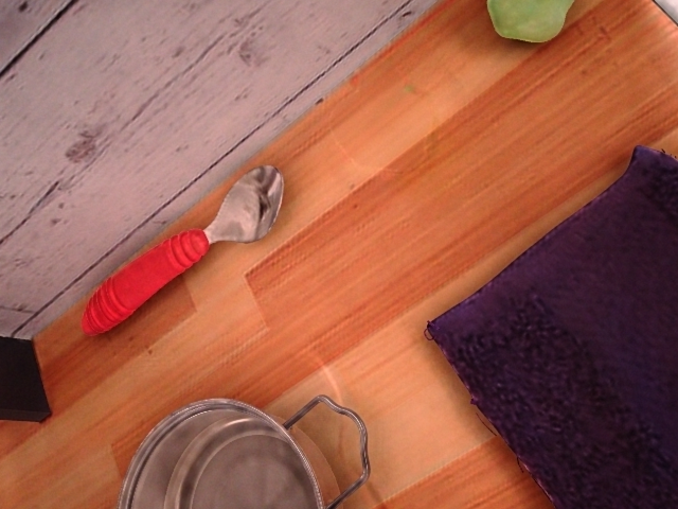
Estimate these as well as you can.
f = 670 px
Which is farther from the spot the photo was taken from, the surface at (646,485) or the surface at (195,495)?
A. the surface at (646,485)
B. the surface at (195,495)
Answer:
B. the surface at (195,495)
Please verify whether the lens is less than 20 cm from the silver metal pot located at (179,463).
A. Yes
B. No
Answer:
B. No
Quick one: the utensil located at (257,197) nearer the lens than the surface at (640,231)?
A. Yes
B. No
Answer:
B. No
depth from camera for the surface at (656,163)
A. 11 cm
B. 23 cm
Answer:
B. 23 cm
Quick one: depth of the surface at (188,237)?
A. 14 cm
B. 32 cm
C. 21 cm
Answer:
B. 32 cm
